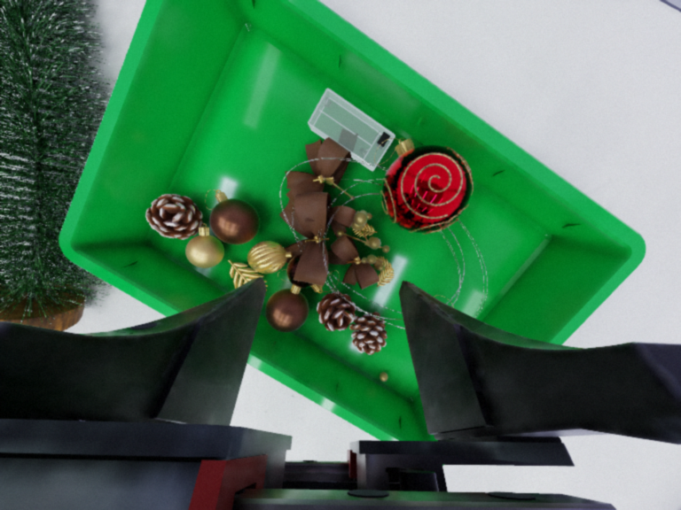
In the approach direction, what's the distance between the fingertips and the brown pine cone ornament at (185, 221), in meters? 0.06 meters
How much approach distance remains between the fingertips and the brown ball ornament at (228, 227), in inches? 2 inches
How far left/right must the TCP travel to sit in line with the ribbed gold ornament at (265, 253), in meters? Left: 0.06 meters
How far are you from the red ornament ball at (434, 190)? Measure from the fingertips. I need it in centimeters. 8 centimeters
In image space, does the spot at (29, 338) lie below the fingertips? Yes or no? Yes
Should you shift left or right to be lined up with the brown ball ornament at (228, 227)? Left
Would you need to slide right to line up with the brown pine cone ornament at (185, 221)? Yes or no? No
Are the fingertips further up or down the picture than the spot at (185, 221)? Down
